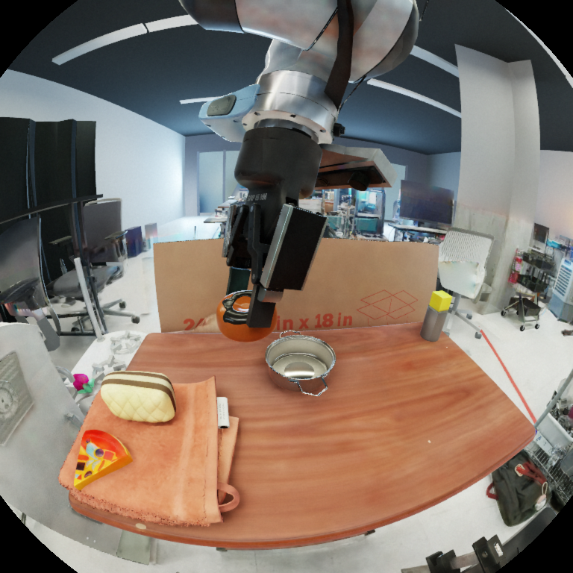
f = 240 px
Operator: Which has the larger distance to the camera, the yellow striped toy near (149, 403) or the grey cylinder near (430, 324)?
A) the grey cylinder
B) the yellow striped toy
Robot: A
Operator: What's the distance from my viewpoint to the yellow cube near (441, 297)?
A) 29.1 inches
B) 14.8 inches
Robot: B
Operator: So how far is the yellow striped toy near (149, 403) from the point at (380, 277)?
A) 8.6 inches
B) 17.6 inches
Robot: B
Operator: Can you tell me whether the metal pot near (305, 360) or the point at (266, 465) is closer to the camera?
A) the metal pot near (305, 360)
B) the point at (266, 465)
Robot: B
Operator: Give the 3D distance separating the metal pot near (305, 360) and the yellow cube near (441, 297).
A) 2.7 inches
B) 10.5 inches
C) 5.3 inches
Robot: B
